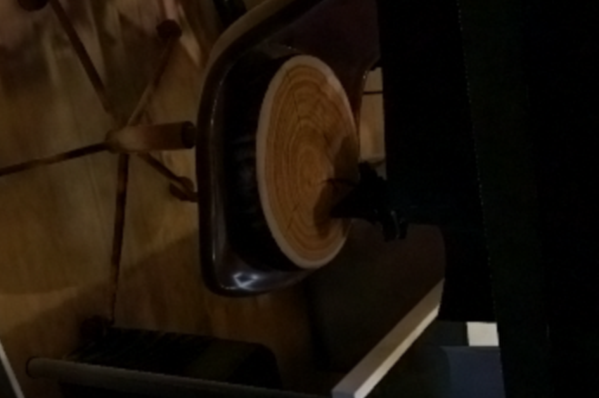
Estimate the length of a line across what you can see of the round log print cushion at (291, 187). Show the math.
Physical size ≈ 35.1 cm
Endpoints: (291, 53), (291, 271)
Size in the image = 271 − 53 = 218 px
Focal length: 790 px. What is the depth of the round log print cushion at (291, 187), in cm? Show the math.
Depth = focal length × physical size ÷ size in the image = 790 × 35.1 ÷ 218 = 127.2 cm
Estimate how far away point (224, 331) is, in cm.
210.8
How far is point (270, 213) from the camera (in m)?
1.24
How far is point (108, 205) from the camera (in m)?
1.73
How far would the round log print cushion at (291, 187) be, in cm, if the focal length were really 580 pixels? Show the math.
Depth = focal length × physical size ÷ size in the image = 580 × 35.1 ÷ 218 = 93.4 cm
